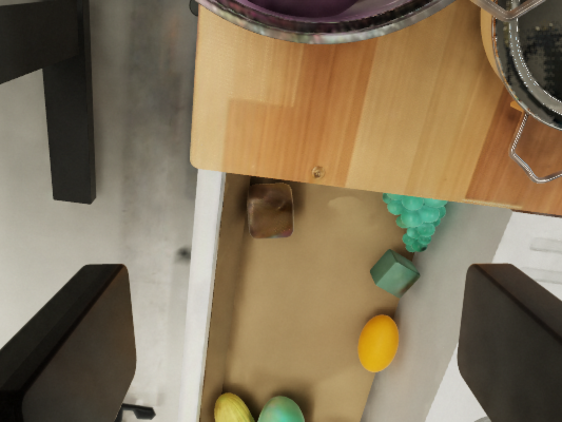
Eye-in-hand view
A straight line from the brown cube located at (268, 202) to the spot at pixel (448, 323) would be 13.5 centimetres long.
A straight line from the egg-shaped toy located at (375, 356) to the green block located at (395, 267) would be 7.5 centimetres long.
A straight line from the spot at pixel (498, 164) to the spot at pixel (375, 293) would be 17.4 centimetres long.
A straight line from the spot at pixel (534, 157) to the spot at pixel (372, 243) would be 14.7 centimetres long.
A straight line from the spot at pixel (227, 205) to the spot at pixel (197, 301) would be 6.3 centimetres long.
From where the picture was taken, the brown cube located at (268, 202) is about 29.7 centimetres away.
